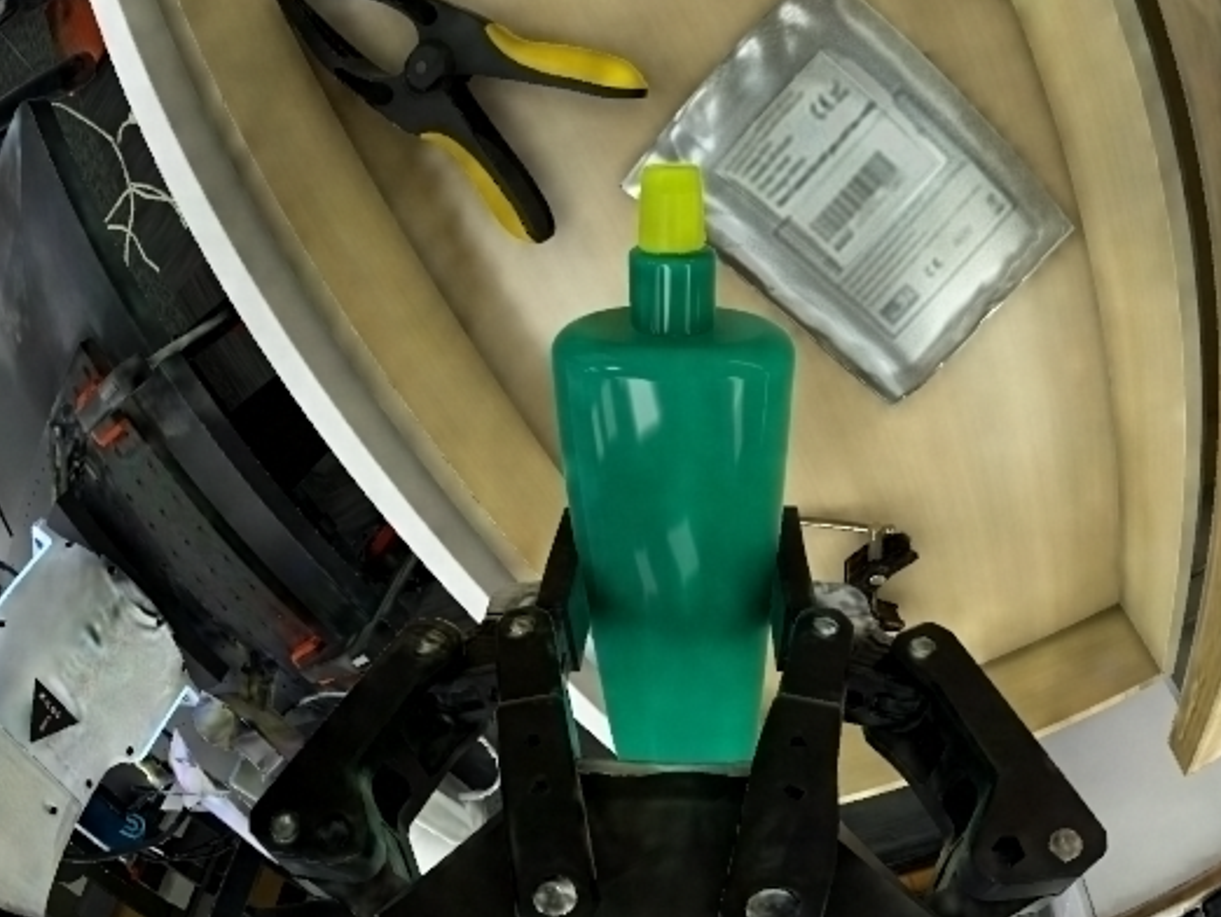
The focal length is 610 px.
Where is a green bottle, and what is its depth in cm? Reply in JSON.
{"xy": [674, 366], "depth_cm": 10.1}
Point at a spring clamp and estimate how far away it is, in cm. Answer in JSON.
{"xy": [417, 99], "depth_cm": 22.2}
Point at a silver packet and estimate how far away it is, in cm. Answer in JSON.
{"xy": [824, 106], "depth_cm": 24.0}
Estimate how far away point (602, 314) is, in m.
0.116
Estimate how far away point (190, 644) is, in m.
0.294
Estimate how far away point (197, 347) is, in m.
0.298
